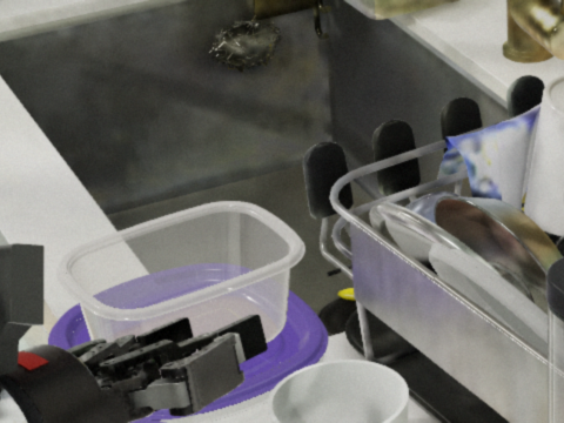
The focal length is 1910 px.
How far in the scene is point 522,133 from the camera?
1375 millimetres

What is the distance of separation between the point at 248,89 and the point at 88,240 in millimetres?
592

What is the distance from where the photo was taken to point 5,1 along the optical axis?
201.9 cm

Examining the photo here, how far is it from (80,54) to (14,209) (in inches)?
17.14

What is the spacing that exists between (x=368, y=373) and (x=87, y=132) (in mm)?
916

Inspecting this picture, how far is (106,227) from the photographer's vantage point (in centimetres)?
156.8

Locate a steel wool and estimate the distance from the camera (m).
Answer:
(247, 34), 2.038 m

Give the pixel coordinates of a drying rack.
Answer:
(487, 355)

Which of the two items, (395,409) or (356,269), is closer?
(395,409)

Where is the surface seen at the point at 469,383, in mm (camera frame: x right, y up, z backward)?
(118, -108, -1205)

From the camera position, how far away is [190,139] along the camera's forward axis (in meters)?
2.106

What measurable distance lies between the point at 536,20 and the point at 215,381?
826 millimetres

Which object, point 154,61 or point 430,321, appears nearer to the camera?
point 430,321

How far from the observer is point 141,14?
2018 millimetres

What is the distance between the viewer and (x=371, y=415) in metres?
1.204

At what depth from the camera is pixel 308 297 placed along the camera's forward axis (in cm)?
190.9

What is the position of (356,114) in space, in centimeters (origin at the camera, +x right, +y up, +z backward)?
(8.2, 10.6, -209.7)

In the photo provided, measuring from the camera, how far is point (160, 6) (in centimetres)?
202.4

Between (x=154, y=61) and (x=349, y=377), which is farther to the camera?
(x=154, y=61)
